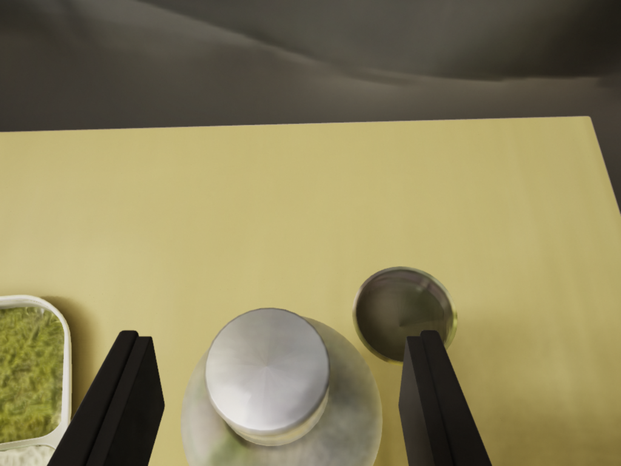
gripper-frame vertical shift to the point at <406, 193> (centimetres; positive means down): 7.5
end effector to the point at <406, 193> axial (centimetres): 24.2
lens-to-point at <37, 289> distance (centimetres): 34.5
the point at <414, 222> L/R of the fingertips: right
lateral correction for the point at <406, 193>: right
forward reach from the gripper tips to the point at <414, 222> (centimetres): 22.3
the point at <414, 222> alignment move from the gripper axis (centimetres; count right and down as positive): 7.5, 8.7
